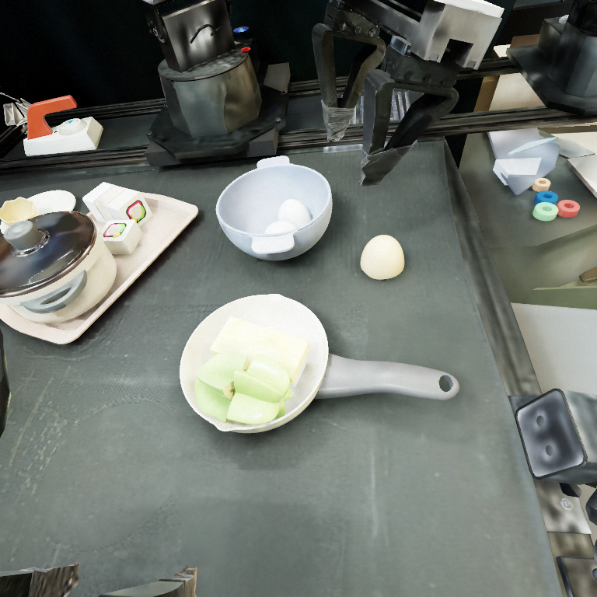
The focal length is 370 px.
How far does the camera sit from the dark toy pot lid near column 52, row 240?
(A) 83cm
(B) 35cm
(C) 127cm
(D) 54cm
(B) 35cm

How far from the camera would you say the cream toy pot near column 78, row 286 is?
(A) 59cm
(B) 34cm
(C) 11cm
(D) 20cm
(B) 34cm

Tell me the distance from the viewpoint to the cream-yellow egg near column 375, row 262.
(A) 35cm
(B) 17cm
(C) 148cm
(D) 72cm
(A) 35cm

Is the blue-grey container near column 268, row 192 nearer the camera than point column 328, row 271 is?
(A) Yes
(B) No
(B) No

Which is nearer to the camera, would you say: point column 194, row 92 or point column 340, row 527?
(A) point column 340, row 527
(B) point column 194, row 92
(A) point column 340, row 527

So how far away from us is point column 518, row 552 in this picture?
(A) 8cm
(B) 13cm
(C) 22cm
(C) 22cm

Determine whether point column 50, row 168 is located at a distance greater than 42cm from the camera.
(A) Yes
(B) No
(A) Yes

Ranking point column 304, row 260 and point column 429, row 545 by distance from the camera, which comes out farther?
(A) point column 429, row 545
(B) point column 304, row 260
(B) point column 304, row 260

